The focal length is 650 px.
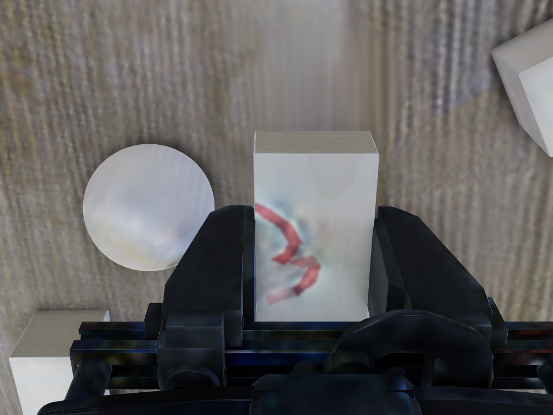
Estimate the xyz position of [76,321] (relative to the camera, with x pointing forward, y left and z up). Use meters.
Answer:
(0.253, 0.078, -0.044)

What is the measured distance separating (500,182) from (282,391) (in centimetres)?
15.4

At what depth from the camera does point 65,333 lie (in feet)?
0.810

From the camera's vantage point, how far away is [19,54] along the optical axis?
21.5cm

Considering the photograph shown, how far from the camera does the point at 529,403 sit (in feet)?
0.361

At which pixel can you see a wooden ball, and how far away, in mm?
(135, 211), 195 mm

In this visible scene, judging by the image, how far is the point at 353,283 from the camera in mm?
165

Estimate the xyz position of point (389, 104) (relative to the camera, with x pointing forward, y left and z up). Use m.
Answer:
(0.221, -0.038, 0.035)

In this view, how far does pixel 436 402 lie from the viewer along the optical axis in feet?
0.359

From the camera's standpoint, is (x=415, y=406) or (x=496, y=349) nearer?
(x=415, y=406)

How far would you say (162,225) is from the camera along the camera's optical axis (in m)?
0.197

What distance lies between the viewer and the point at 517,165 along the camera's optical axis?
231 millimetres

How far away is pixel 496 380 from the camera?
0.130 meters

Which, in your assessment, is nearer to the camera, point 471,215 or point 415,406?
point 415,406

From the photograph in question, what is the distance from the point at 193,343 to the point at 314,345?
0.024 metres

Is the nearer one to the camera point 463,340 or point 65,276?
point 463,340

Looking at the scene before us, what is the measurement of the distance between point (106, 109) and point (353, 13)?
0.293 ft

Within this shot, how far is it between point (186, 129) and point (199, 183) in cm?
2.8
